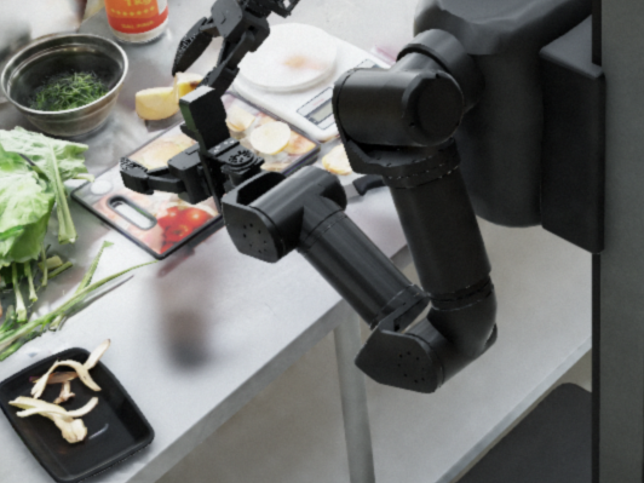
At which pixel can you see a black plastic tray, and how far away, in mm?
(109, 438), 2665 mm

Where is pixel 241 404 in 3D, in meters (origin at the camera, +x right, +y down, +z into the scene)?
(-0.104, 0.212, 2.739)

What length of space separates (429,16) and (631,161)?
0.930 ft

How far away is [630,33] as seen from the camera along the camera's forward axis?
2293 mm

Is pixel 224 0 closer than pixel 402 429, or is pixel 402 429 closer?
pixel 224 0

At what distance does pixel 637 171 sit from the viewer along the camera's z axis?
2417mm

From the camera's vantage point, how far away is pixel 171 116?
3127 millimetres

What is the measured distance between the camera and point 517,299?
367.8cm

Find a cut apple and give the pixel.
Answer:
(280, 136)

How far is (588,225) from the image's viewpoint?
2.51 metres

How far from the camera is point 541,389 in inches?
139.35

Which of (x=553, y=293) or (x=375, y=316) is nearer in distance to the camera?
(x=375, y=316)

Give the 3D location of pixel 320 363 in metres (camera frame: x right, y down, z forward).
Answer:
(-0.003, 0.208, 3.605)

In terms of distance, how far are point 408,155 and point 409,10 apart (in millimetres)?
911

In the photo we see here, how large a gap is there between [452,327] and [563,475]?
0.89 meters

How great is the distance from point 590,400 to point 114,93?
36.32 inches

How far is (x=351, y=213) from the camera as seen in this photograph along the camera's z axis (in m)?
2.94

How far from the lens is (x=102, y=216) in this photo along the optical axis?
9.728ft

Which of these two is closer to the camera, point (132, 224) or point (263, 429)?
point (132, 224)
